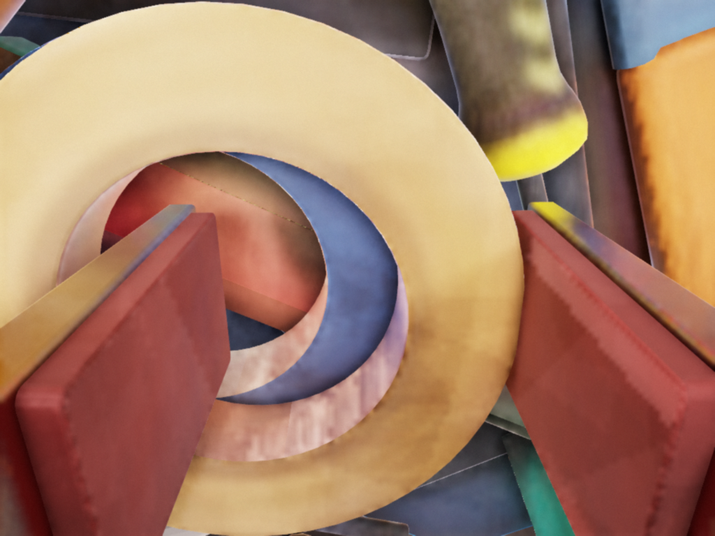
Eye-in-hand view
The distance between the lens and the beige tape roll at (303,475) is 0.076 m.
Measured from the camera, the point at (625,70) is 0.097 m away.
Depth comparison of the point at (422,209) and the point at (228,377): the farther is the point at (228,377).
